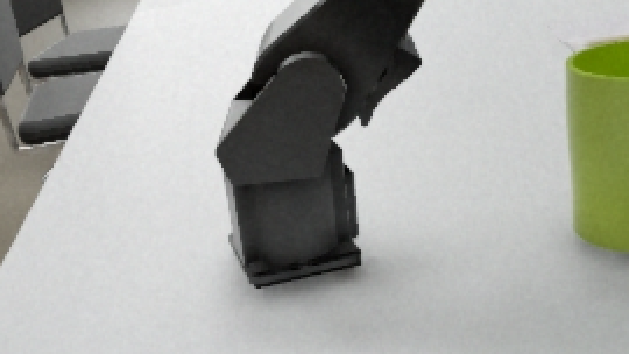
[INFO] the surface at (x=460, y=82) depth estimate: 75.7 centimetres
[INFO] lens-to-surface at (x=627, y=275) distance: 42.5 centimetres
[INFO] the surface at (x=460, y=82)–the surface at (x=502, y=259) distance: 33.2 centimetres
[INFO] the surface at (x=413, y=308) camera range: 41.4 centimetres
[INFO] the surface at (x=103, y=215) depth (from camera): 56.8 centimetres
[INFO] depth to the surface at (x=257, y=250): 44.9 centimetres
